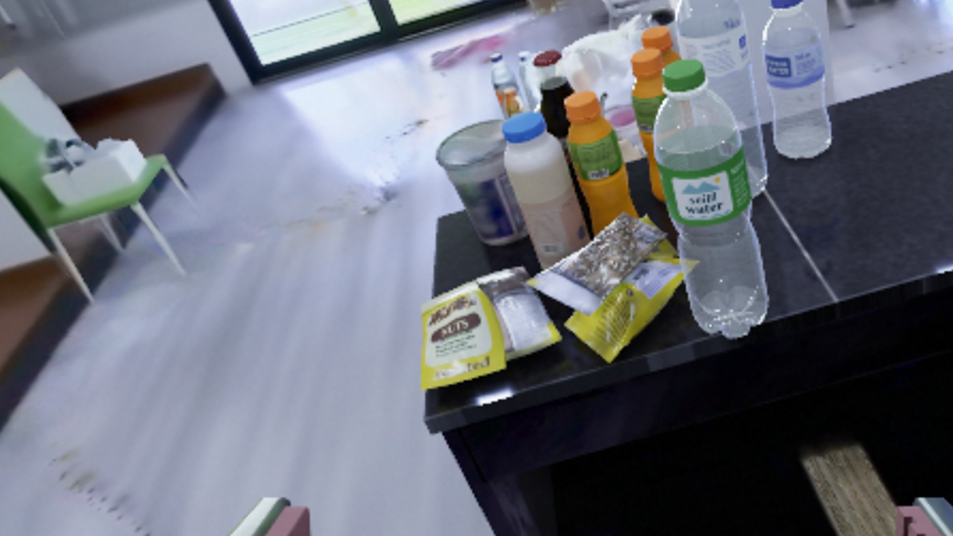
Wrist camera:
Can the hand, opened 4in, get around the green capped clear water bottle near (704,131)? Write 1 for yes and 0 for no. 1
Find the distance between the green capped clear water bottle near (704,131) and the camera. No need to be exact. 21in
